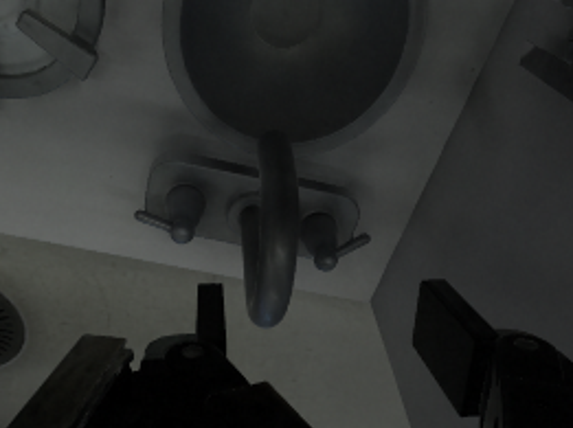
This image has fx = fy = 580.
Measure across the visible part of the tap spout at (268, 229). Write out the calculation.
Actual span ≈ 10.3 cm
Endpoints: (268, 131), (268, 328)
Span in pixels = 328 - 131 = 197 px
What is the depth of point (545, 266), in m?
0.283
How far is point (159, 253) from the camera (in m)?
0.464
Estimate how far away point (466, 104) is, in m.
0.389
